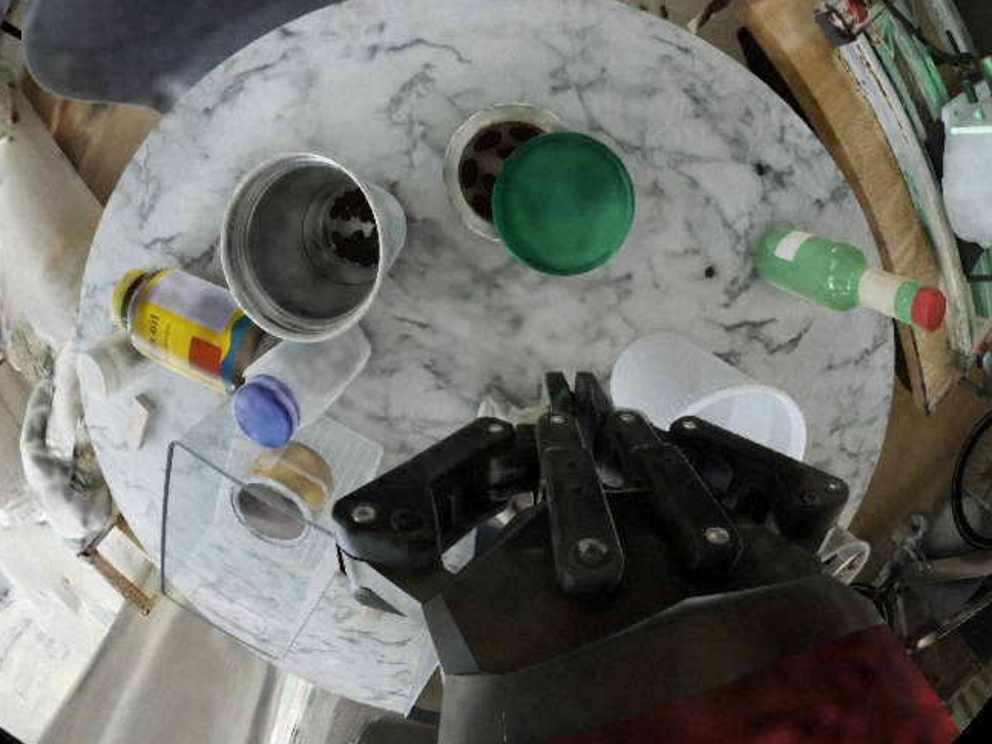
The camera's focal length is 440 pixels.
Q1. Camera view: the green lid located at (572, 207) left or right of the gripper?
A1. right

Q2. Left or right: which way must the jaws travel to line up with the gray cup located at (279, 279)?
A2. left

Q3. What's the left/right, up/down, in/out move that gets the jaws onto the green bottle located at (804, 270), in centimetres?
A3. right: 18.9 / up: 4.0 / forward: 9.3

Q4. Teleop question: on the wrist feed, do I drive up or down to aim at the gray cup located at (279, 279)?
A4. up

